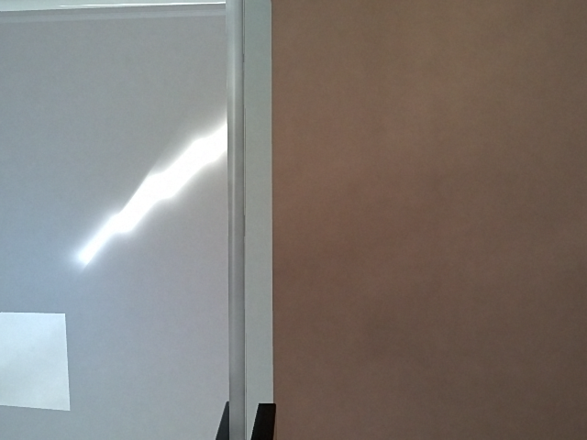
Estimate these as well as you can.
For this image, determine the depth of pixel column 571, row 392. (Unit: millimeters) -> 225
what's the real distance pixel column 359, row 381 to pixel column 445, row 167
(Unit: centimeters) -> 10.5
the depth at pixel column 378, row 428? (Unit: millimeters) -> 237
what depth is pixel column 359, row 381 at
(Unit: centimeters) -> 23.5
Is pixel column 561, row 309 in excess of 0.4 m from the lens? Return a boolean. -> false
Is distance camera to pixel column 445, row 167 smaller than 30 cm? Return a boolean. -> true
